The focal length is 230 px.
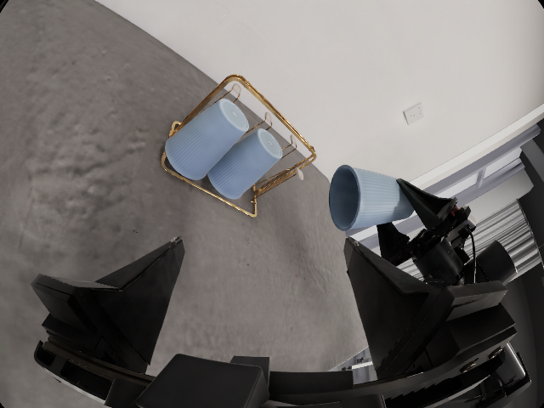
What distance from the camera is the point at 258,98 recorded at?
1.077ft

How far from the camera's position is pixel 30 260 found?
0.14 metres

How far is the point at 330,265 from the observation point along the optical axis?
27.75 inches

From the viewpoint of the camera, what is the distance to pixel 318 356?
0.45m

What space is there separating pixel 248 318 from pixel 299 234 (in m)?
0.31

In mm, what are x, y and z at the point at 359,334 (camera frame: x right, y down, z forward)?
(301, 450, 675)

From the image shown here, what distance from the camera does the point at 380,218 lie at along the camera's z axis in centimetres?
26.7

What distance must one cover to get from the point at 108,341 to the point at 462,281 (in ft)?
1.14

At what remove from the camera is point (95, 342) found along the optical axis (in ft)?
0.17

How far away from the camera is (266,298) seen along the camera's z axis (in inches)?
16.23

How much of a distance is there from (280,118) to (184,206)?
211 mm

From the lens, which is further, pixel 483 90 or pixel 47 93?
pixel 483 90

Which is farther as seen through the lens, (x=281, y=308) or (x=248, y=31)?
(x=248, y=31)

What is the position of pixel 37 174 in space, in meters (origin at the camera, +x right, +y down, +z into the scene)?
(-0.276, -0.035, 0.172)

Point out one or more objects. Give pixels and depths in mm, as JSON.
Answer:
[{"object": "blue cup", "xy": [264, 150], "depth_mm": 329}, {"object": "gold cup holder", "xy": [238, 78], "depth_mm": 297}]

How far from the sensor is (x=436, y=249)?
23.9 cm

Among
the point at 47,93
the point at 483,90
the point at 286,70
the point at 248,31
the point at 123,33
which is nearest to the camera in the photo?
the point at 47,93

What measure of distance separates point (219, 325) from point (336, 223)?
22.5 centimetres
